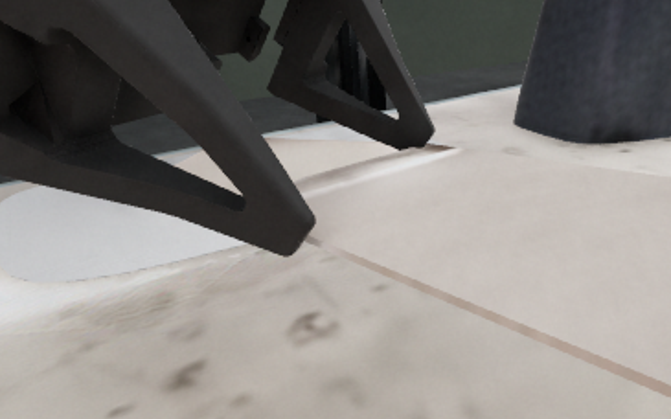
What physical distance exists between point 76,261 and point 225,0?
0.177 meters

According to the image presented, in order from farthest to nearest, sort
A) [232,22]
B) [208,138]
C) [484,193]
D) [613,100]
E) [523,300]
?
[613,100], [232,22], [484,193], [208,138], [523,300]

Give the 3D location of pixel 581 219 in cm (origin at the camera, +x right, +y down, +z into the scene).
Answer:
(6.3, 0.3, 9.8)

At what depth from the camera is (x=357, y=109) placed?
0.564 ft

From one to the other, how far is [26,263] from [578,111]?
0.425 metres

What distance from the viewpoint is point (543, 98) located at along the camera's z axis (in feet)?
1.312

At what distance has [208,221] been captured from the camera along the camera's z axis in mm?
112

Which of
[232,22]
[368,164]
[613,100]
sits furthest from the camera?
[613,100]

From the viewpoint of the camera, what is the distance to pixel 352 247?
9.9cm

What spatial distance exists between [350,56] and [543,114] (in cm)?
39.6

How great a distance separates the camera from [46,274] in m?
0.262

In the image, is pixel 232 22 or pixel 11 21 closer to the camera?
pixel 11 21

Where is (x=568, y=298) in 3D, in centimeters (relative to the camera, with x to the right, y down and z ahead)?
(4.4, 1.7, 7.3)

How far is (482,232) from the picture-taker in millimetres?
98

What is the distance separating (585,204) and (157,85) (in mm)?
107

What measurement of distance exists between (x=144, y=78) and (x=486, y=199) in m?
0.087

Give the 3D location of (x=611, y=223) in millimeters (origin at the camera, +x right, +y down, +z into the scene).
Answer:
(69, 4, 95)

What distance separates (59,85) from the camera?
0.355ft

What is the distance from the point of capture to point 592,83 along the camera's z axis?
34.6cm

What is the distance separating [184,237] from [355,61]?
0.547 meters

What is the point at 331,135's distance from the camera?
1.520 feet

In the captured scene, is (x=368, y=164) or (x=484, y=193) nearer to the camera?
(x=484, y=193)

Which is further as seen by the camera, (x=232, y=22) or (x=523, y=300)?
(x=232, y=22)
